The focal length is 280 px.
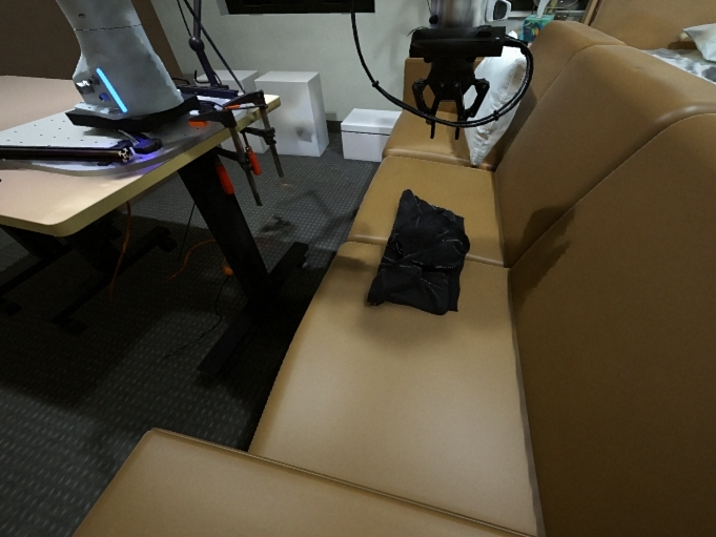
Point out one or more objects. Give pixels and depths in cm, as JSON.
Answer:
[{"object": "white box lid", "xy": [380, 124], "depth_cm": 195.2}, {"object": "white lidded box", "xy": [374, 148], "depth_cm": 205.1}, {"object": "black garment", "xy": [428, 243], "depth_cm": 76.2}]

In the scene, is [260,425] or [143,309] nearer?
[260,425]

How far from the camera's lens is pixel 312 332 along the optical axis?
0.642 metres

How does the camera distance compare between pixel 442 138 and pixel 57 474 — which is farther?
pixel 442 138

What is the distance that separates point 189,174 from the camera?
730mm

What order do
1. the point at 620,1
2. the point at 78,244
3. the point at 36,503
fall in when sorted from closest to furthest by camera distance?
the point at 36,503
the point at 78,244
the point at 620,1

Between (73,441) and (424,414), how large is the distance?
44.77 inches

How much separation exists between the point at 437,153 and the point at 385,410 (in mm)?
1064

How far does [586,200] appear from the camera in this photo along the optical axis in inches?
21.38

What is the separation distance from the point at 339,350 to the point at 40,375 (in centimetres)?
125.2

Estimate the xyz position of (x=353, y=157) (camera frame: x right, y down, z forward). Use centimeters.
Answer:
(-1.9, -86.0, 215.1)

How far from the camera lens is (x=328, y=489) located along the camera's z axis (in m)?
0.257

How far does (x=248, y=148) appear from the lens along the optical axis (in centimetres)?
85.0

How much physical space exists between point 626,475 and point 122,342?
4.998 feet

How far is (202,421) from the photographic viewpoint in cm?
97.4

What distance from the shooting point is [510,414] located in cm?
51.2

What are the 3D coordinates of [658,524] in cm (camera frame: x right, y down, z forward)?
(30.8, 26.1, 27.9)

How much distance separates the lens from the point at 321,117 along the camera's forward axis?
7.035 ft
